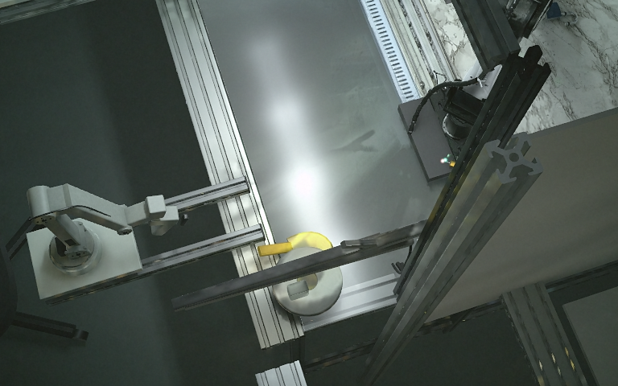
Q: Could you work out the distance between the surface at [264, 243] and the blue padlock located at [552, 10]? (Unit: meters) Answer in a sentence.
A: The vector from the surface at [264, 243] to the blue padlock located at [552, 10] has a length of 0.85 m.
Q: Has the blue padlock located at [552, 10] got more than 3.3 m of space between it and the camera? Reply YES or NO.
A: NO.
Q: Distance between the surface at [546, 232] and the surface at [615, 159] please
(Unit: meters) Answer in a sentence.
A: The segment joining the surface at [546, 232] and the surface at [615, 159] has a length of 0.28 m.
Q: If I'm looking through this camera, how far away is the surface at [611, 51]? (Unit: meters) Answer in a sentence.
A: Along the camera's viewing axis, the surface at [611, 51] is 1.78 m out.
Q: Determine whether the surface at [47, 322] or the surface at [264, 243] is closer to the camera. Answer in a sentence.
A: Of the surface at [264, 243] and the surface at [47, 322], the one nearer the lens is the surface at [264, 243].
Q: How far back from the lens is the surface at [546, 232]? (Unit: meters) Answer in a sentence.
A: The camera is separated from the surface at [546, 232] by 1.15 m.
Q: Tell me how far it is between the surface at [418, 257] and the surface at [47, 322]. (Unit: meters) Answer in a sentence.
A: The straight-line distance between the surface at [418, 257] and the surface at [47, 322] is 1.31 m.
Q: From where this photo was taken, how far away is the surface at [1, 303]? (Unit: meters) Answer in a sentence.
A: The camera sees the surface at [1, 303] at a depth of 1.85 m.
